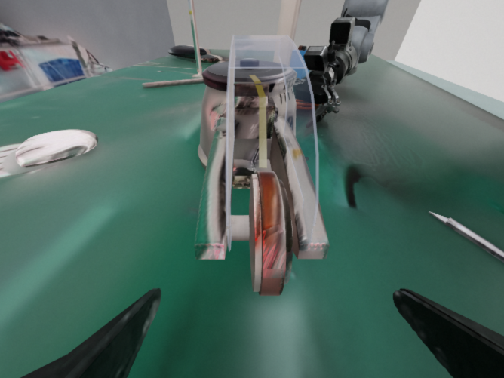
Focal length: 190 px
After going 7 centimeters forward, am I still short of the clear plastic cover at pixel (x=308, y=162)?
No.
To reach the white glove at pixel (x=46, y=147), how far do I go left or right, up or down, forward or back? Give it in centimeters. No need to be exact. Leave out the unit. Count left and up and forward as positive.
34, 7, 24
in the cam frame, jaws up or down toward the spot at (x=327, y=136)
up
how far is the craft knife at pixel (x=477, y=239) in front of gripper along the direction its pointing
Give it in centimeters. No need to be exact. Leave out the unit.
12
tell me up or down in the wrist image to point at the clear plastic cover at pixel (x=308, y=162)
up
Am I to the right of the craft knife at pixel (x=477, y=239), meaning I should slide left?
No.
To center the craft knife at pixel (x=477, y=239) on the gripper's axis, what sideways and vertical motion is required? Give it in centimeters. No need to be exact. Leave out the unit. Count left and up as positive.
-24, -4
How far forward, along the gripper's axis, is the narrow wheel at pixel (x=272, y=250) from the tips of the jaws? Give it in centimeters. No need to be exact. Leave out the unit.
2
